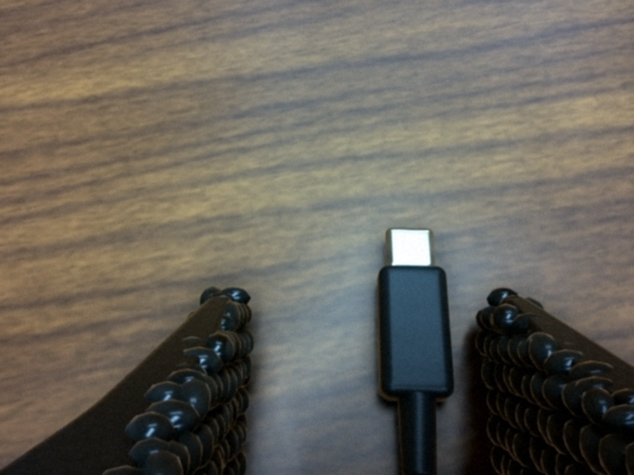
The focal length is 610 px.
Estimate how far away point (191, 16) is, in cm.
13.0
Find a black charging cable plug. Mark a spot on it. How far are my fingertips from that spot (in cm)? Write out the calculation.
Where the fingertips would meet: pixel (366, 333), depth ~ 9.0 cm
Black charging cable plug: pixel (404, 370), depth ~ 9.2 cm
Ahead = object depth - fingertip depth = 9.2 - 9.0 = 0.2 cm
Right of the fingertips ~ 0.6 cm
Down from the fingertips ~ 0.6 cm
Straight-line distance = sqrt(ahead**2 + right**2 + down**2) = sqrt(0.2**2 + 0.6**2 + 0.6**2) = 0.9 cm
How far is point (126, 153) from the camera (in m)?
0.116
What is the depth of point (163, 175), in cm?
11.4
